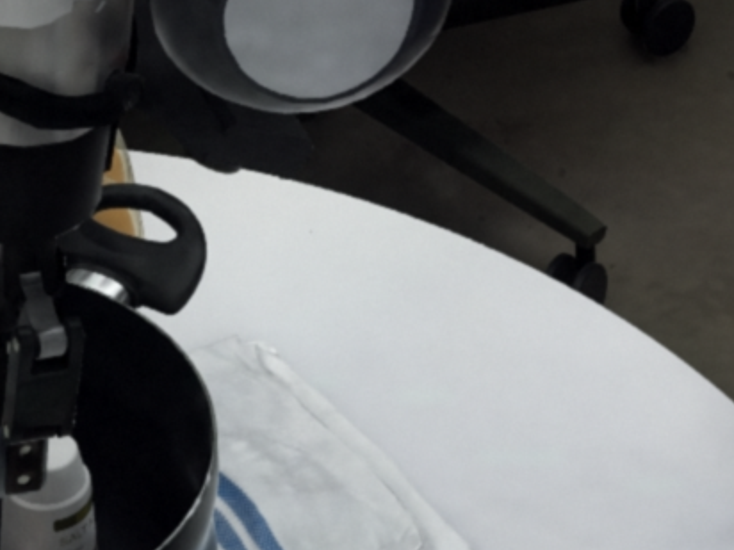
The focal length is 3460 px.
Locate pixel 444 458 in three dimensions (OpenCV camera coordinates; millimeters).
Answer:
(36, 85, 1605)

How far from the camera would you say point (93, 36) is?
1230mm

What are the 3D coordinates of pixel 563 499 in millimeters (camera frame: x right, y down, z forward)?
(90, 103, 1583)

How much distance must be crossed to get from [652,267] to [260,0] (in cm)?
173.9

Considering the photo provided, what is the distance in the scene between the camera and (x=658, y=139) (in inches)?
117.31

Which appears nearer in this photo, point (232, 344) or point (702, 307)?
point (232, 344)

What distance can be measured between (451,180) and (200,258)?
1392 millimetres

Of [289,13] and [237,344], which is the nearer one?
[289,13]

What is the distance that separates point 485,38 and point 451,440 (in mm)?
1513

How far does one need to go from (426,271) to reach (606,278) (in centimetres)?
107.2

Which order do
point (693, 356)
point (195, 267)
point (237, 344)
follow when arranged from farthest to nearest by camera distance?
point (693, 356) → point (237, 344) → point (195, 267)

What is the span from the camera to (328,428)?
5.267ft

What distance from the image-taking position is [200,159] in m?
1.265

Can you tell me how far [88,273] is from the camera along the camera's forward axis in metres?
1.545

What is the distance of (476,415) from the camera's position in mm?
1629

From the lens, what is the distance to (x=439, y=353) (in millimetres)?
1666

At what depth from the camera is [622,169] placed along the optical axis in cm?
294.5
